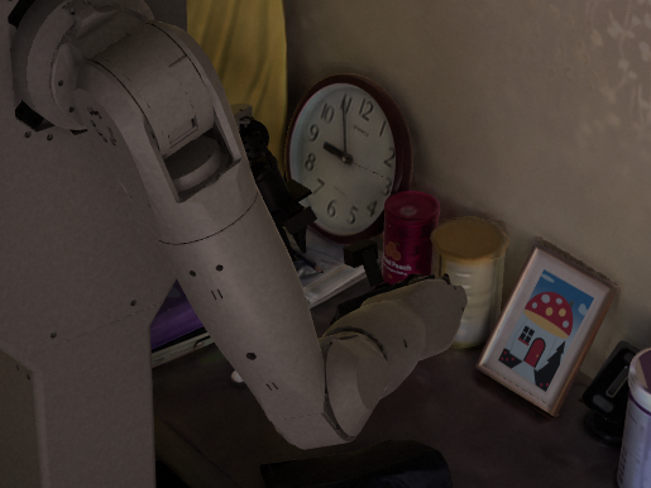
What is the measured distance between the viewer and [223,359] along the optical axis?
2.666 m

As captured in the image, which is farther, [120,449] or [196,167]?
[120,449]

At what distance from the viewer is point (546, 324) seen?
2.596 metres

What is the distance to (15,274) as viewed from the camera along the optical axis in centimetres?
194.9

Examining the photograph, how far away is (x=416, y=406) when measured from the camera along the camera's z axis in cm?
258.2

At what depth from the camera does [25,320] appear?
1.986 metres

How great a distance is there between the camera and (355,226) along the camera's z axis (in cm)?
286.2

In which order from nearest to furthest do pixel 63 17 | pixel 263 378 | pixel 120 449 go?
1. pixel 63 17
2. pixel 263 378
3. pixel 120 449

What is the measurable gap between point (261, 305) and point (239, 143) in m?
0.168

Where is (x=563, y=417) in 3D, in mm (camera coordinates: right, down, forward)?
(330, 241, 2567)

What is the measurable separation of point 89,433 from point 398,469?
1.451 ft

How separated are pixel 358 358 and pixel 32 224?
379 millimetres

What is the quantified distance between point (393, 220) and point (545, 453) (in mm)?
434

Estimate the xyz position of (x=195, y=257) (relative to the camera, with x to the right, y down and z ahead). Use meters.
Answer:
(-0.128, 0.013, 1.823)

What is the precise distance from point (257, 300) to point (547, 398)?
0.830 metres

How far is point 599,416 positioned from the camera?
2557 mm

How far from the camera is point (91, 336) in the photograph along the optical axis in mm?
2059

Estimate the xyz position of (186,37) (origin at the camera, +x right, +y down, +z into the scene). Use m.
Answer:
(-0.132, -0.197, 1.764)

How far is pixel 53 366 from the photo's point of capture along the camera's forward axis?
2041 mm

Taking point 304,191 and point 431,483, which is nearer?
point 431,483

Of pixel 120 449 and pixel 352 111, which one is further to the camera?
pixel 352 111

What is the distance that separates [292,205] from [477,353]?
1.131 ft

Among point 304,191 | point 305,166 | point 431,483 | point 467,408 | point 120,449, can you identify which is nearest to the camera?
point 120,449
